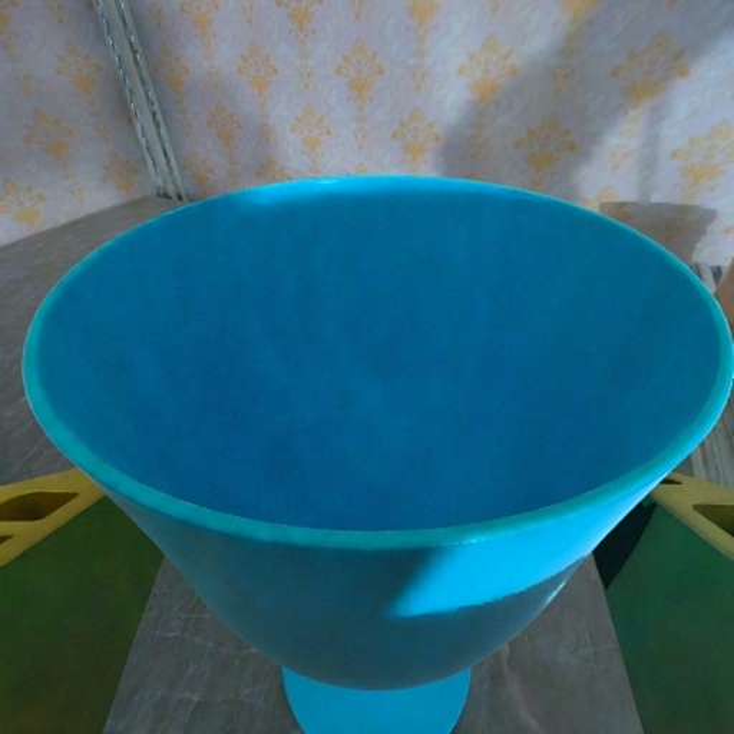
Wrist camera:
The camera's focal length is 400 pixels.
### Which way to the blue wine glass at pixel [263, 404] from the tool tip, left or right?
left

### So is the spot at pixel [541, 294] left of the fingers, or right of them?
right

### How far off is the spot at pixel [384, 336] from the hand's fingertips in mm? Digits only.
37

### How much reach is still needed along the approach axis to get level with the blue wine glass in mm? Digits only.
18

### Is the gap between the fingertips and the spot at pixel [376, 423] smaller than 50 mm?
yes

